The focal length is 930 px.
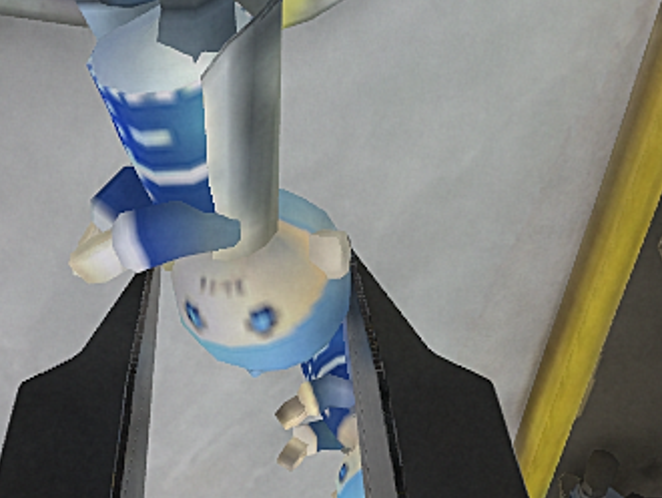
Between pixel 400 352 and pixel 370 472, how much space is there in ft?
0.046

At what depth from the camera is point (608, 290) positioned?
0.250 meters

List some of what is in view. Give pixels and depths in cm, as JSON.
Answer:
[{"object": "figurine", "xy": [157, 35], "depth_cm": 9.1}]

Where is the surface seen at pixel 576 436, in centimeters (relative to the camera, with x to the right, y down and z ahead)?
(7.3, 5.6, 29.7)

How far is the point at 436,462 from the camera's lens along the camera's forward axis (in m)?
0.090

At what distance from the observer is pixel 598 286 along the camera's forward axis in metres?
0.248

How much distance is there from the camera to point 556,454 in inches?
11.53

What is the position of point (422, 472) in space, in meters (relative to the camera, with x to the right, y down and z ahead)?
(0.008, 0.020, 0.089)

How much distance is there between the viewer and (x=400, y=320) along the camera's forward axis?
10.8 cm

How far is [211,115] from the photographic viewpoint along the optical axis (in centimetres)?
9.2

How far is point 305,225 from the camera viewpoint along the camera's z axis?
11.6cm

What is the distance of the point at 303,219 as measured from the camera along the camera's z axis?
116 millimetres
